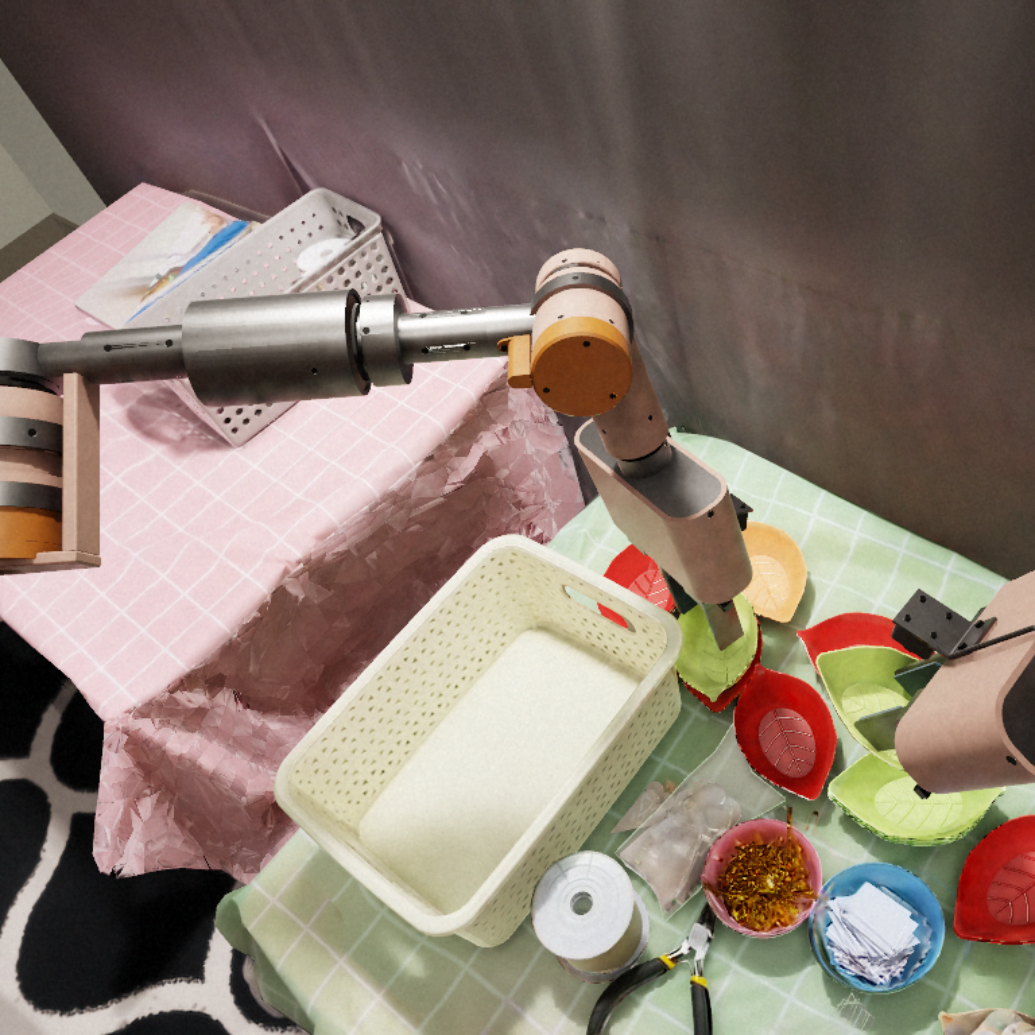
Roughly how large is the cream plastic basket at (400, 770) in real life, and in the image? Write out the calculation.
True span ≈ 27.7 cm
Edge pixels: (365, 887), (610, 580)
Apparent span = sqrt((610 - 365)^2 + (887 - 580)^2) = 393 px
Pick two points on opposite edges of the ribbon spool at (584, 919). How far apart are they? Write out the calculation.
True span ≈ 6.9 cm
Edge pixels: (544, 947), (633, 888)
Apparent span = sqrt((633 - 544)^2 + (947 - 888)^2) = 107 px
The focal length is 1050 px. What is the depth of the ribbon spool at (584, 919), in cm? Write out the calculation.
Depth = focal length * true span / apparent span = 1050 * 6.9 / 107 = 67.7 cm
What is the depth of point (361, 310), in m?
0.570
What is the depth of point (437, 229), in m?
1.100
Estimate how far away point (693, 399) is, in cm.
98.0
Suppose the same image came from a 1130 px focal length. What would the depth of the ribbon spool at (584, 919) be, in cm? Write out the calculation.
Depth = focal length * true span / apparent span = 1130 * 6.9 / 107 = 72.9 cm
